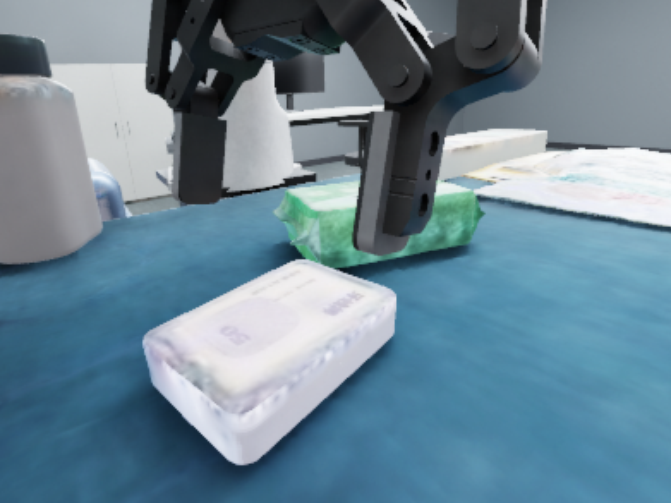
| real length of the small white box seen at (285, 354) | 9.0 cm |
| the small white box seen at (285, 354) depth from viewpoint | 12.8 cm |
